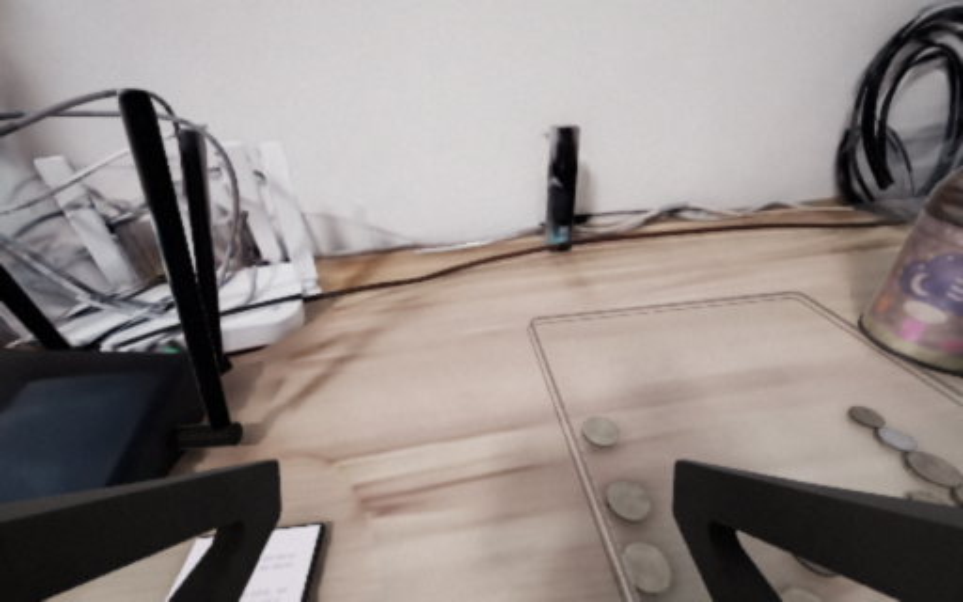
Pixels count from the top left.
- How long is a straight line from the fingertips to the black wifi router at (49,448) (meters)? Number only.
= 0.297
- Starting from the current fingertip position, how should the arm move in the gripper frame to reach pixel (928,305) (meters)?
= right: 0.346, up: 0.019, forward: 0.210
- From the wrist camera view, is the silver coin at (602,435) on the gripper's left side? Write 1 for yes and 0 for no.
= 0
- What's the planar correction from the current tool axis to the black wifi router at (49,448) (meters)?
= left: 0.258, down: 0.058
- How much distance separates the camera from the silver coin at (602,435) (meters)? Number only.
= 0.267
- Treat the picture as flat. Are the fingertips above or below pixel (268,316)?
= below
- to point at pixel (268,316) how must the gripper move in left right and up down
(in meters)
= left: 0.202, up: 0.001
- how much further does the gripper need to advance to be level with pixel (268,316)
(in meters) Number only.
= 0.277
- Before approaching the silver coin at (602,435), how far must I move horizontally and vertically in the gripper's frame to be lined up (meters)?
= right: 0.084, down: 0.065
